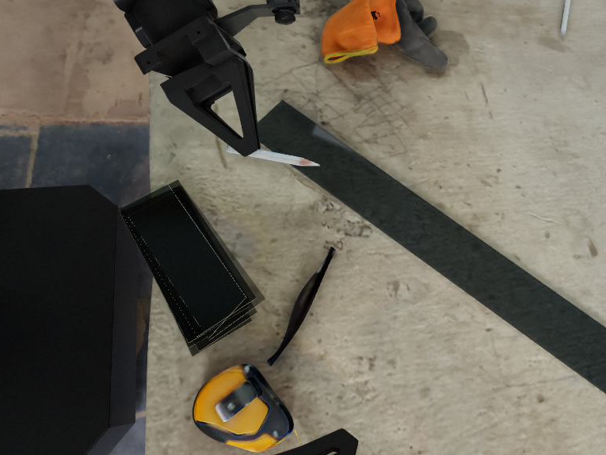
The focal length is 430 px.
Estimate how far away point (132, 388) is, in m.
1.032
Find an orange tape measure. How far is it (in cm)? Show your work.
Position in the image: (257, 422)
Opposite edges: (212, 377), (266, 450)
Size in the image = √((266 − 212)² + (450 − 377)²) = 91 px
Physical size ≈ 7.7 cm
Distance from the camera = focal length × physical size / size in the image = 430 × 7.7 / 91 = 36.4 cm
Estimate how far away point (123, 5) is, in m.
0.339
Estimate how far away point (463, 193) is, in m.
0.550
